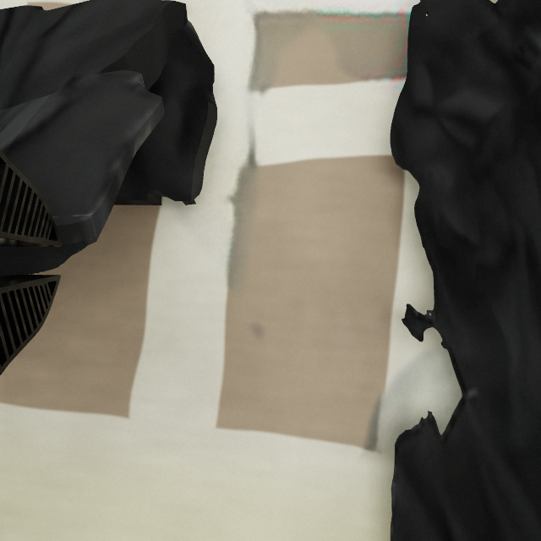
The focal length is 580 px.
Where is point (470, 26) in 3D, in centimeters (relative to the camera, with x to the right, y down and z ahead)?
(10.5, -12.8, 30.3)

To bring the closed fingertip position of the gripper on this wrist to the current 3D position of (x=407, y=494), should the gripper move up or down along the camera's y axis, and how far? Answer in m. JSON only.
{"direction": "down", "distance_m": 0.108}

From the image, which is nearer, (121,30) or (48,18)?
(121,30)

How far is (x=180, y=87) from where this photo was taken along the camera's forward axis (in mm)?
297

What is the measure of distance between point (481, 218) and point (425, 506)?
141 millimetres

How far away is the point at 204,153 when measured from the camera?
1.040 ft

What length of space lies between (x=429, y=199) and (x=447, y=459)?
0.414ft

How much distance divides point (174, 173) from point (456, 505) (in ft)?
0.698

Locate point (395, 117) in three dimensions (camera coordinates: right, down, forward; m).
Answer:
(0.065, -0.079, 0.299)

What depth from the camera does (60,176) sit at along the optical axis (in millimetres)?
196

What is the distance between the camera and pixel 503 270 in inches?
11.11

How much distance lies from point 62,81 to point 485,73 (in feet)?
0.679

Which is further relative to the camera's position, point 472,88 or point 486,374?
point 472,88

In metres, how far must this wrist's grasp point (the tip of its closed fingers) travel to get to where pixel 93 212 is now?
0.027

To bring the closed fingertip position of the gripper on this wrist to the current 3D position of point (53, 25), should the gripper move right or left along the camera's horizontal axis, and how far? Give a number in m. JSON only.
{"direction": "left", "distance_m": 0.029}

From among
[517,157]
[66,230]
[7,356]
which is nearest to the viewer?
[7,356]

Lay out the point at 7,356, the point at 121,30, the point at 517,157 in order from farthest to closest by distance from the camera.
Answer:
1. the point at 517,157
2. the point at 121,30
3. the point at 7,356

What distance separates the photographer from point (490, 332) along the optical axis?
278mm

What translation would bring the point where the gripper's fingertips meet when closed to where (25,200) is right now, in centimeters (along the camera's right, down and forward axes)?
(1.1, -1.6, -2.0)

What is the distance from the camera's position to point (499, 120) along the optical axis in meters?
0.294

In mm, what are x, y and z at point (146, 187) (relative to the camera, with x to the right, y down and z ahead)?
(-65, -43, 302)

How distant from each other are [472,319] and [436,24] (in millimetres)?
156

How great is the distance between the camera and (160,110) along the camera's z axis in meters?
0.229

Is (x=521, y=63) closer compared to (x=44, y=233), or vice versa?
(x=44, y=233)

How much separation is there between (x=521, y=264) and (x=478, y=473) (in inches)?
4.01

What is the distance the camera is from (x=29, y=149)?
20.4 cm

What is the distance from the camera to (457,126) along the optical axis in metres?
0.295
